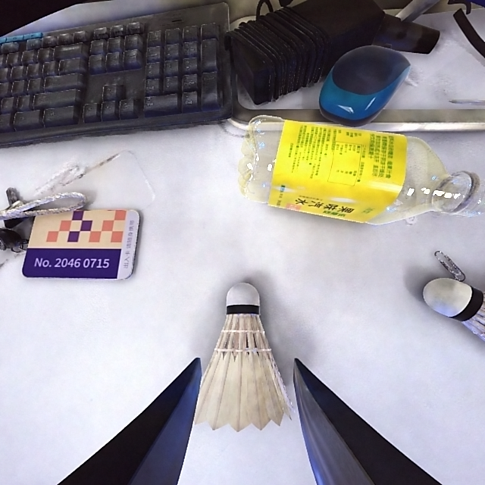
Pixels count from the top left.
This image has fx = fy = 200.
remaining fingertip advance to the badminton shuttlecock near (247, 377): 0.8 inches
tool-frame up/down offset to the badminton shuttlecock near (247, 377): down by 0.8 inches
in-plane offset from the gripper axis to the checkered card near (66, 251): left by 6.6 inches, up by 1.4 inches
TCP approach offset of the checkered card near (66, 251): 4.1 inches
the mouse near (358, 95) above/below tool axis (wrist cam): up by 6.5 inches
